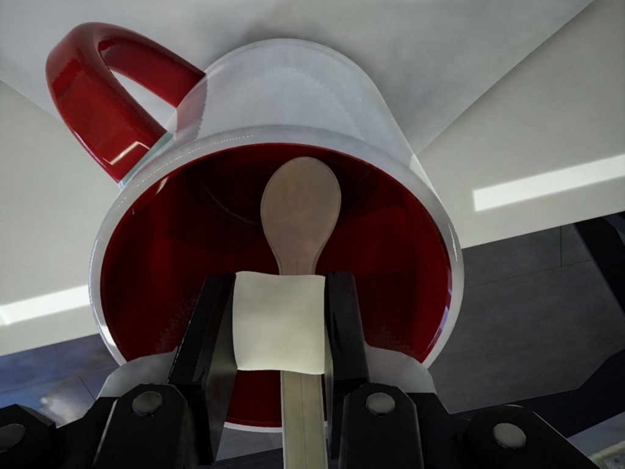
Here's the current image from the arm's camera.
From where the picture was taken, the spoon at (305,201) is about 20.3cm away.
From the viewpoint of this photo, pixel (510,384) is 148.0cm away.
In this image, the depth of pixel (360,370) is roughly 8.6cm.
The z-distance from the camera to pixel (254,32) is 19.3cm.
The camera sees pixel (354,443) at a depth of 7.0cm.
